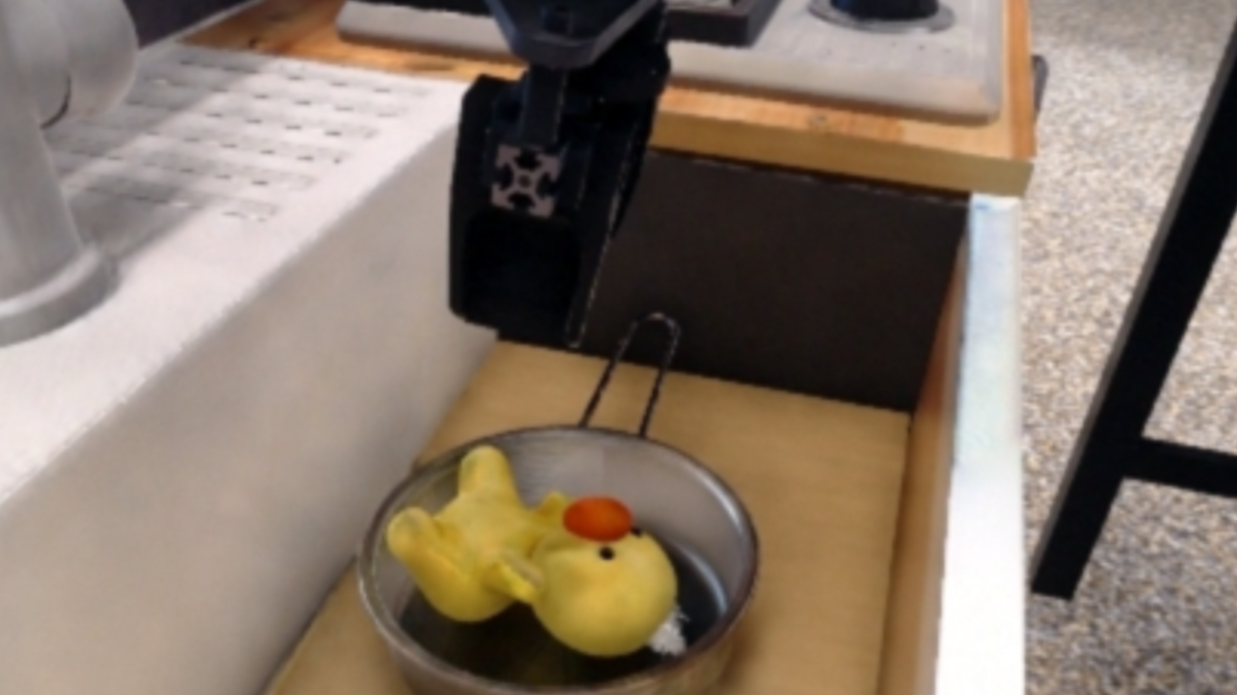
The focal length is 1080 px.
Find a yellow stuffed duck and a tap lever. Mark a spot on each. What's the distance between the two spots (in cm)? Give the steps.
Yellow stuffed duck: at (592, 555), depth ≈ 25.6 cm
Tap lever: at (109, 59), depth ≈ 22.1 cm
Gap across the image ≈ 14.4 cm
Depth gap = 25.6 − 22.1 = 3.5 cm
Total distance = √(gap across the image² + depth gap²) = √(14.4² + 3.5²) = 14.8 cm
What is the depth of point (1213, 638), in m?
0.89
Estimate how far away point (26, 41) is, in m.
0.20
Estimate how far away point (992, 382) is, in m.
0.23
